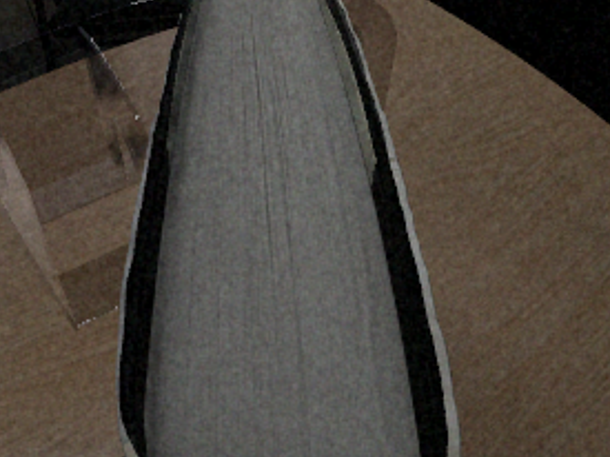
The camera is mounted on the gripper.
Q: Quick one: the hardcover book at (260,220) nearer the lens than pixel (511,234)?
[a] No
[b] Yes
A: b
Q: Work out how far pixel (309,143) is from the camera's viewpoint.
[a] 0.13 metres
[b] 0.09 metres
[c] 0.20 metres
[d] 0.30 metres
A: b
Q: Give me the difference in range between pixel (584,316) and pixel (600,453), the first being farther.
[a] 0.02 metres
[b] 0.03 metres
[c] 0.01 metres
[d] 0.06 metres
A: d
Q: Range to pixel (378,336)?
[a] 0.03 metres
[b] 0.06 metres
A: b
